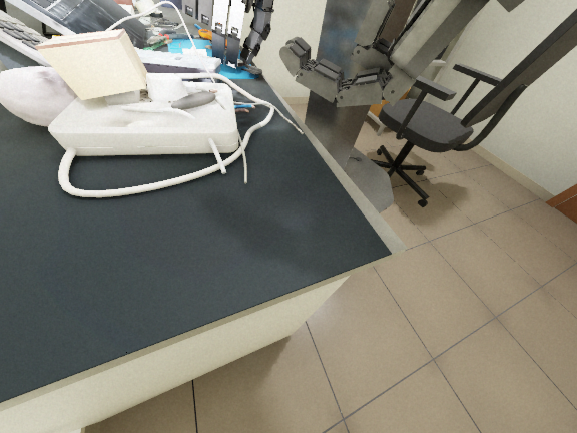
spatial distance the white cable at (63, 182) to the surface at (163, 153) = 11 cm
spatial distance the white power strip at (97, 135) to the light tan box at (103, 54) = 9 cm
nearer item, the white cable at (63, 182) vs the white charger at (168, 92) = the white cable
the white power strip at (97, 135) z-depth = 25 cm
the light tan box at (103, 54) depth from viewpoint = 24 cm
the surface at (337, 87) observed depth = 23 cm
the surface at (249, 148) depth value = 32 cm
